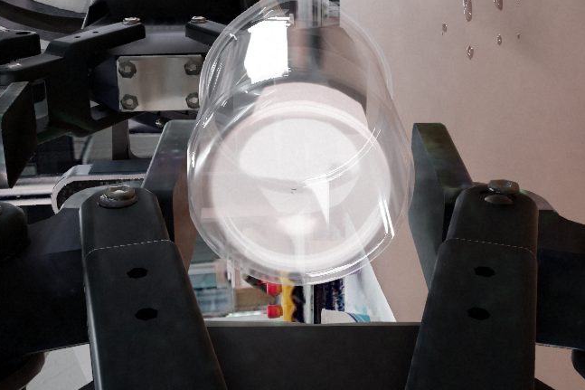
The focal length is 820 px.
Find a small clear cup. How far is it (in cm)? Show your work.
Location: (255, 167)
Edges: (190, 137), (407, 137)
Apparent span = 407 - 190 = 217 px
True span ~ 3.9 cm
Distance = focal length * true span / apparent span = 820 * 3.9 / 217 = 14.7 cm
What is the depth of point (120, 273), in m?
0.095
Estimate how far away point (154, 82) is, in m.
0.291
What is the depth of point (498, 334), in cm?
8.3
